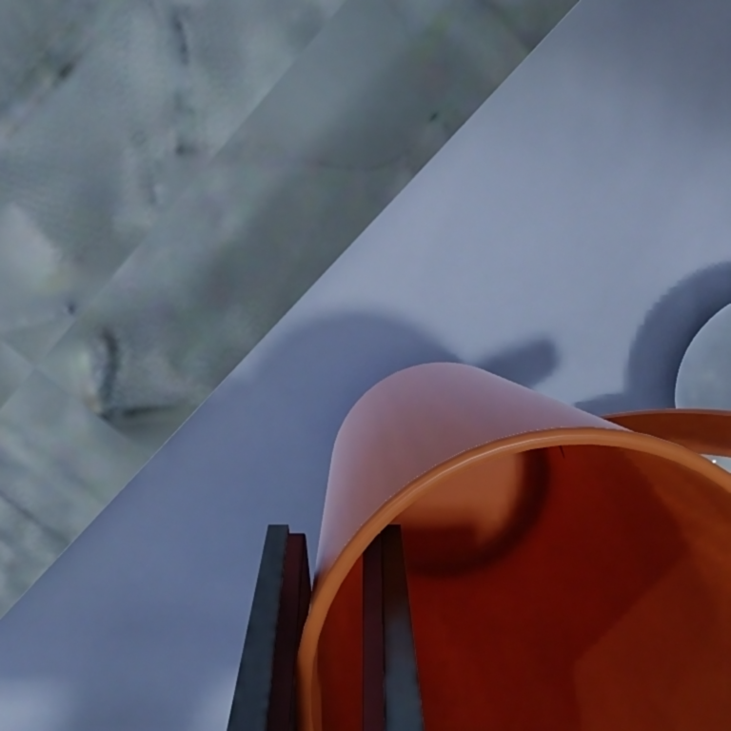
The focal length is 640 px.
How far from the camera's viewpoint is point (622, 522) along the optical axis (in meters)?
0.154

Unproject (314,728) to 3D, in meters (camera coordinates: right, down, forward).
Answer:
(-0.008, 0.055, 0.098)

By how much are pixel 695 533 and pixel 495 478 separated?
0.079 m

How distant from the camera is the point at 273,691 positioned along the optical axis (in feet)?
0.297

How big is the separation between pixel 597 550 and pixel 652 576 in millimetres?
23

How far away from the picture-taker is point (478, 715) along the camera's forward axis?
14.4 cm

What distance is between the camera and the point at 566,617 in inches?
6.40

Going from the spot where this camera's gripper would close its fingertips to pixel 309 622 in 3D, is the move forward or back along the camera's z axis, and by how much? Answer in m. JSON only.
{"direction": "back", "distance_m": 0.025}

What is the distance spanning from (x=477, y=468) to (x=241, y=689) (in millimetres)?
120

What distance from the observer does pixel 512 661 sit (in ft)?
0.524

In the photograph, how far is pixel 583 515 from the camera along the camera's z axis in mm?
173

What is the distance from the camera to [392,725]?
0.086 metres

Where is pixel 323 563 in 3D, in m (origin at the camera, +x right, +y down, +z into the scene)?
(-0.007, 0.033, 0.106)

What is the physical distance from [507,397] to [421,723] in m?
0.061

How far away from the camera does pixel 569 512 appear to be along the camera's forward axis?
0.181 m

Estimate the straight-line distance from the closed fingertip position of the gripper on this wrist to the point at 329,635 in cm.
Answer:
1.9

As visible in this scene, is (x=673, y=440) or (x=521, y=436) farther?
(x=673, y=440)

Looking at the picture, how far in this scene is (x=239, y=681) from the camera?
0.091m

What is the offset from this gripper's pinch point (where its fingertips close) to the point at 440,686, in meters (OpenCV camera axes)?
(0.023, 0.038, 0.033)

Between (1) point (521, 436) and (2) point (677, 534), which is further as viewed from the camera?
(2) point (677, 534)

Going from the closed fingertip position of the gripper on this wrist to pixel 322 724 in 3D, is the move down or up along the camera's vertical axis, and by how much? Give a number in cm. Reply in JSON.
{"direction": "down", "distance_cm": 2.1}

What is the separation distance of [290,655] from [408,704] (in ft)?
0.060

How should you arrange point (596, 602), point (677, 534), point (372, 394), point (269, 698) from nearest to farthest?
point (269, 698), point (677, 534), point (596, 602), point (372, 394)

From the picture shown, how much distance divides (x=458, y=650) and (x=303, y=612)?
0.248 ft

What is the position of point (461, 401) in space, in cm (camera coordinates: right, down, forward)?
(1.9, 0.7, 12.7)

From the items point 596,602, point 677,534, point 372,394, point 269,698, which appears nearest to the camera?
point 269,698

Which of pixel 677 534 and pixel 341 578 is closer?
pixel 341 578
